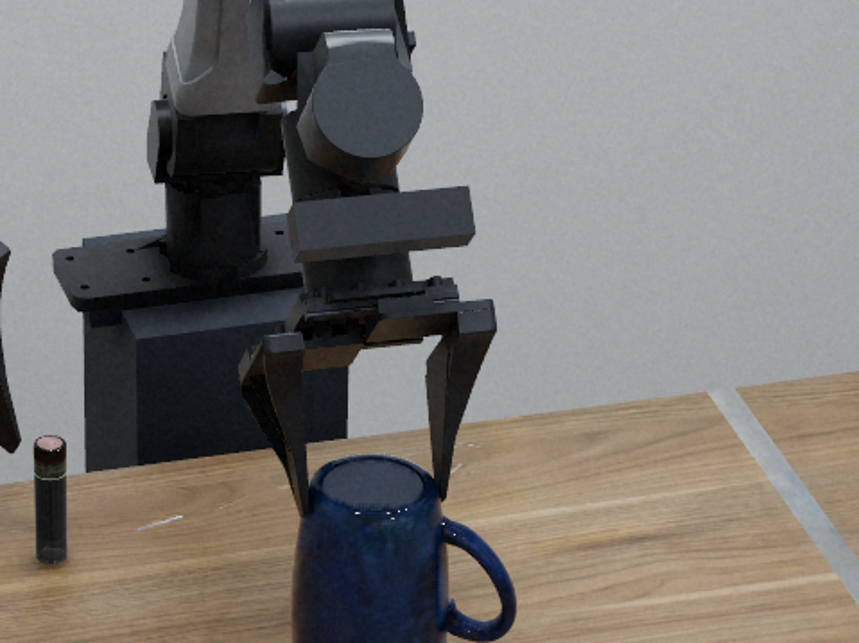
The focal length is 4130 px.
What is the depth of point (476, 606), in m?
2.322
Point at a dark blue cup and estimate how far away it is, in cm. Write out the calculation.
Location: (357, 588)
Edges: (292, 572), (507, 572)
Size in pixels = 507 - 292 = 215 px
True size ≈ 11.4 cm
Distance = focal length × true size / size in pixels = 4130 × 11.4 / 215 = 219.0 cm
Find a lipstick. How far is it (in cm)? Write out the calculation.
Location: (52, 461)
Edges: (50, 435), (50, 480)
Size in pixels = 480 - 435 = 45 px
True size ≈ 2.5 cm
Distance = focal length × true size / size in pixels = 4130 × 2.5 / 45 = 229.4 cm
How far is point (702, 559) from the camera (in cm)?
236.9
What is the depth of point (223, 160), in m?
2.561
